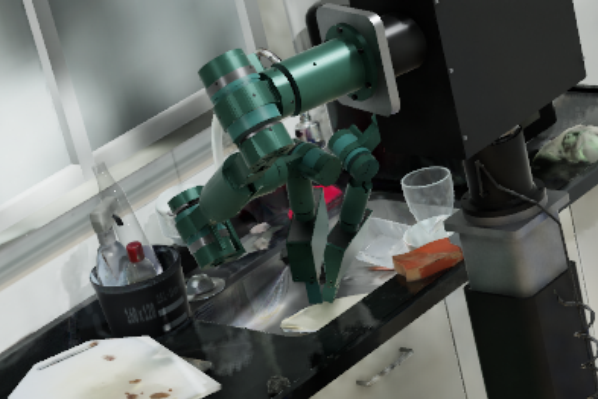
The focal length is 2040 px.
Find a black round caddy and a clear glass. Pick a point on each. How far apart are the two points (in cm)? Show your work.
Black round caddy: at (162, 314), depth ≈ 360.9 cm
Clear glass: at (429, 209), depth ≈ 377.7 cm
Offset across the image ≈ 52.7 cm
Depth offset = 377.7 − 360.9 = 16.8 cm
Straight-line distance = √(offset across the image² + depth offset²) = √(52.7² + 16.8²) = 55.3 cm
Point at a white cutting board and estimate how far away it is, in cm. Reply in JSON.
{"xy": [102, 389], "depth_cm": 342.0}
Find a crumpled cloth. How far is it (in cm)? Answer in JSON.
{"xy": [580, 137], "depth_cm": 385.9}
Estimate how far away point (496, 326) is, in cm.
326.5
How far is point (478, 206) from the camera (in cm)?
319.6
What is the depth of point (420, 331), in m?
3.58
